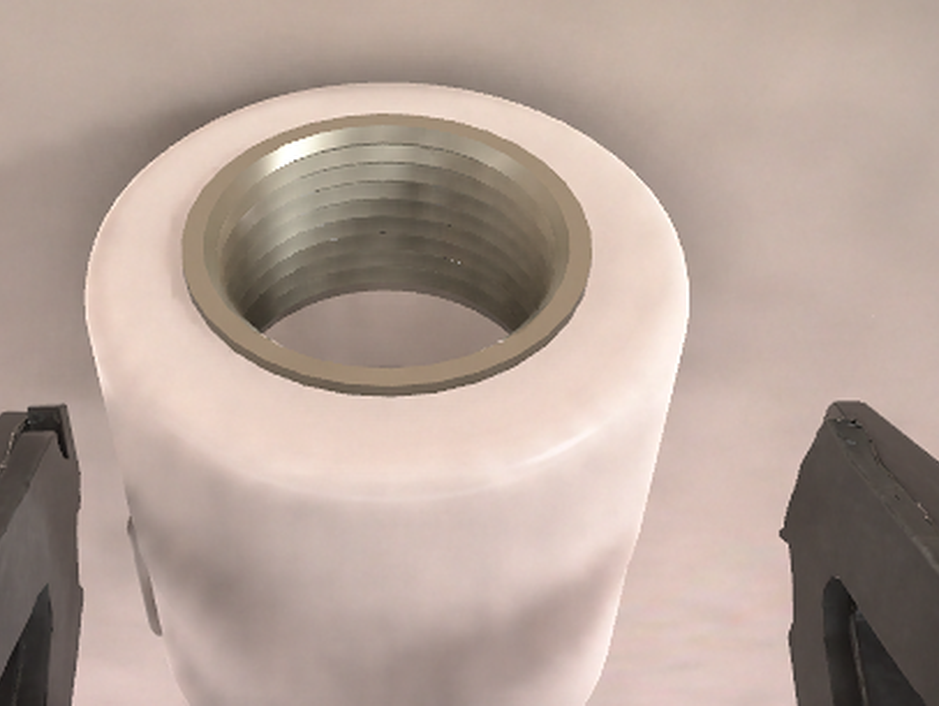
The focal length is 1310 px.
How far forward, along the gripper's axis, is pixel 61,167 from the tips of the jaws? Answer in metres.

Approx. 0.02 metres

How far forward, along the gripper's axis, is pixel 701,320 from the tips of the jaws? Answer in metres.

Approx. 0.02 metres

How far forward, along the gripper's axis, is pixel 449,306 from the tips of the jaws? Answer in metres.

Approx. 0.01 metres

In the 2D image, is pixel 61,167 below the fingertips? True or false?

False

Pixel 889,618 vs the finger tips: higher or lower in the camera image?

Lower

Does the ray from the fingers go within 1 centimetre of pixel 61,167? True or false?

False

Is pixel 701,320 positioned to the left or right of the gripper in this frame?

Right

